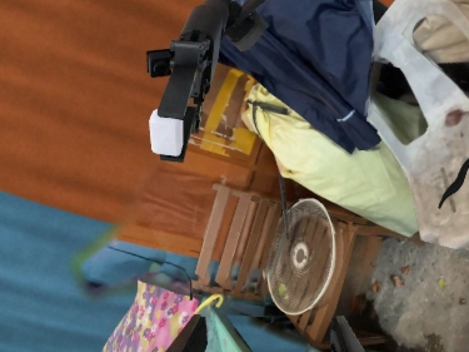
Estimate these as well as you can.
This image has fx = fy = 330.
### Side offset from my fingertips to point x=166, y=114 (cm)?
8.1 to the left

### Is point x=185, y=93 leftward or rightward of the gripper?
left

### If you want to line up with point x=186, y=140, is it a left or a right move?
left

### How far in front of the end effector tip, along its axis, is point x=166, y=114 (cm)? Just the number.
5.1

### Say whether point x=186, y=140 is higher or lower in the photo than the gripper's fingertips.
higher

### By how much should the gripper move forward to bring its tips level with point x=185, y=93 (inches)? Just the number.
2.7

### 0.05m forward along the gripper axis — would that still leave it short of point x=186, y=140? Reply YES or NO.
YES

